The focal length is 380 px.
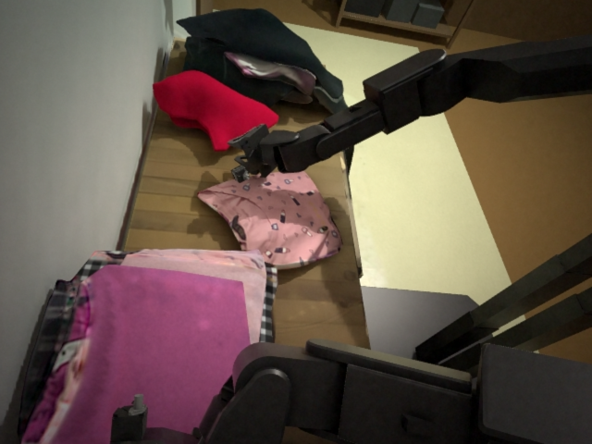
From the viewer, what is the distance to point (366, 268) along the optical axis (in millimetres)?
1835

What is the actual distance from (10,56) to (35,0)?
0.269 ft

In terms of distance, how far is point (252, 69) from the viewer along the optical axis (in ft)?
3.248

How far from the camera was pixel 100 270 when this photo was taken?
0.461 m

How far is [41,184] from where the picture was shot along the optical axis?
1.461 feet

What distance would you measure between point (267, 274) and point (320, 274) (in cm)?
23.4

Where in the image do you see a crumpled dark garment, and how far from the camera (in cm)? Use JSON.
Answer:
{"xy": [248, 33], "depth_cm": 102.4}

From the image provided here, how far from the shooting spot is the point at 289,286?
0.784 metres

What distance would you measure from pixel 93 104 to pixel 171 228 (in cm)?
29.1

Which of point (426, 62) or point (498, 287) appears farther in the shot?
point (498, 287)

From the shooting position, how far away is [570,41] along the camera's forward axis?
25.63 inches

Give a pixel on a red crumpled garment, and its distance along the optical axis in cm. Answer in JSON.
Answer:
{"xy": [179, 92], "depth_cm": 90.2}

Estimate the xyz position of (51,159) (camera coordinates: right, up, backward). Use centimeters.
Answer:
(-29.7, 7.6, -46.6)

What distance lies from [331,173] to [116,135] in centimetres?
51.1

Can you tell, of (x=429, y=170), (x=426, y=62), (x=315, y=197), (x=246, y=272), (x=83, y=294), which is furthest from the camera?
(x=429, y=170)

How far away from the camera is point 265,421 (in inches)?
12.59

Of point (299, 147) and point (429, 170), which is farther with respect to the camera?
point (429, 170)

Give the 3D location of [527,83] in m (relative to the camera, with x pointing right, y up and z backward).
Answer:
(0.408, 0.244, -0.676)

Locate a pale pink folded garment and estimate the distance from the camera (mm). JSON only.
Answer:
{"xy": [249, 263], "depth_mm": 581}

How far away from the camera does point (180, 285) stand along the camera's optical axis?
505 millimetres
